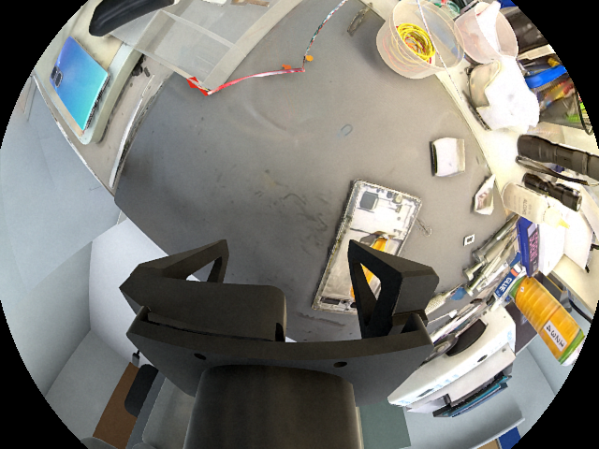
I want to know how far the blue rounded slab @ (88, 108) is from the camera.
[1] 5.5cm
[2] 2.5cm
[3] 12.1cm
3
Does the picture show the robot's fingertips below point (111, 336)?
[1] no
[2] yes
1
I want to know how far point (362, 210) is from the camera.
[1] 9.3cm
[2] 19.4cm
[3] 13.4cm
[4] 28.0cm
2
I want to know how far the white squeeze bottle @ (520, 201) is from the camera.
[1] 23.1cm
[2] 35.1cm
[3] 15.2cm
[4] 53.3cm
3
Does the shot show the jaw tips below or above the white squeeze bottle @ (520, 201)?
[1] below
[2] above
1
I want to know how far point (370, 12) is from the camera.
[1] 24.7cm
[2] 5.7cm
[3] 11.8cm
3
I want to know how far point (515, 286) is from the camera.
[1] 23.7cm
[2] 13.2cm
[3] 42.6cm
1
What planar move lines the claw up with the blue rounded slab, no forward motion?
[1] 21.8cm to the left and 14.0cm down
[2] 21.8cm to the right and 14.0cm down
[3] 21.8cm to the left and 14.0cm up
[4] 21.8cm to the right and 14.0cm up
3
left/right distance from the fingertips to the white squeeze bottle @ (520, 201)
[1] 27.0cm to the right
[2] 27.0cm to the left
1
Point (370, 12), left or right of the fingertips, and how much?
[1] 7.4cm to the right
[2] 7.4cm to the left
1
